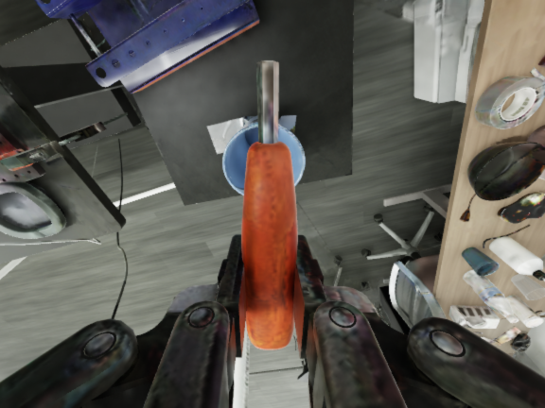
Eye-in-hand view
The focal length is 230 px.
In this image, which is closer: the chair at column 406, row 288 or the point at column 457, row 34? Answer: The point at column 457, row 34.
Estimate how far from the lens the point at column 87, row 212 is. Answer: 42.0 cm.
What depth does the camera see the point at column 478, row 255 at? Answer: 84.6 cm.
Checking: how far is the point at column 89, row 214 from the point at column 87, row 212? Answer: 0.7 cm.
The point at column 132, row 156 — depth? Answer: 135.6 cm.
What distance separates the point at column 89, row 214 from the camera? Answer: 42.4 cm.
